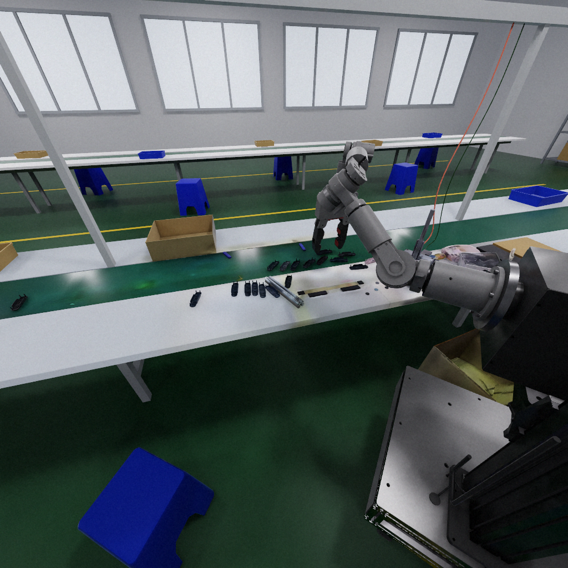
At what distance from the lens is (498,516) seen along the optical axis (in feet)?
1.783

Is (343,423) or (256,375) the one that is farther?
(256,375)

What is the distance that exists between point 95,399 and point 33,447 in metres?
0.283

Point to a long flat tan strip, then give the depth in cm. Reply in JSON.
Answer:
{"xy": [343, 287], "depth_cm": 105.0}

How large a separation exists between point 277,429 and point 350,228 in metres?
1.207

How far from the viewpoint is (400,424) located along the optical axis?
33.19 inches

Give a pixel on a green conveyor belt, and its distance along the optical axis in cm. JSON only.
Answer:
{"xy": [103, 282], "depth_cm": 110.0}

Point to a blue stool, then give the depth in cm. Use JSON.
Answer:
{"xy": [140, 516], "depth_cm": 74.2}

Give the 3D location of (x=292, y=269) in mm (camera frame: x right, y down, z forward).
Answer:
(41, -67, 1163)

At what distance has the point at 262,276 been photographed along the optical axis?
1.126m

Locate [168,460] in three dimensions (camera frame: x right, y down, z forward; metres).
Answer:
(-0.531, 0.811, 1.121)

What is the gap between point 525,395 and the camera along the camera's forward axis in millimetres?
525

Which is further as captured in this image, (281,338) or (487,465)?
(281,338)

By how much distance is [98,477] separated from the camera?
3.523 feet

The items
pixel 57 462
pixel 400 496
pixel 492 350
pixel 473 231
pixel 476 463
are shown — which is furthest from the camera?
pixel 473 231

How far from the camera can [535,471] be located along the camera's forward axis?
0.483 meters

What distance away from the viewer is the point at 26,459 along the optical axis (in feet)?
3.706

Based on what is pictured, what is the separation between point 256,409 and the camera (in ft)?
4.279

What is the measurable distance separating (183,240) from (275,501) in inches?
48.05

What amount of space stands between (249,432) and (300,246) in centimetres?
99.2
